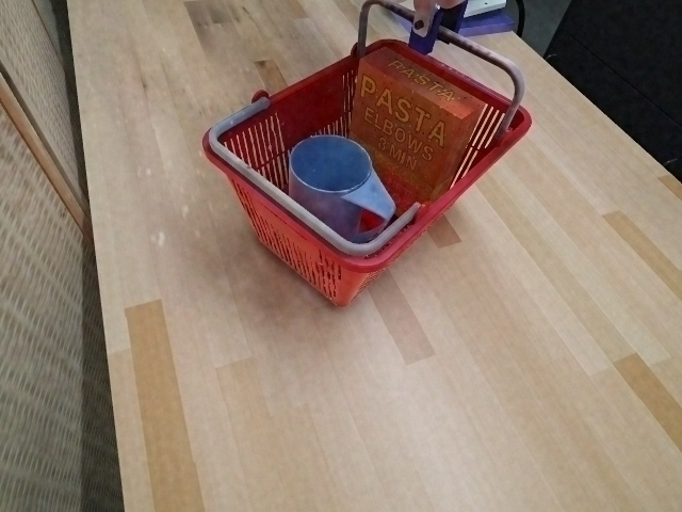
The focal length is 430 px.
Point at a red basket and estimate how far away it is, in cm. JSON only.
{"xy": [255, 191], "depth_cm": 34.5}
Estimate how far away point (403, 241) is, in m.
0.329
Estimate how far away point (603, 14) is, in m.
0.878
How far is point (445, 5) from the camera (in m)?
0.291
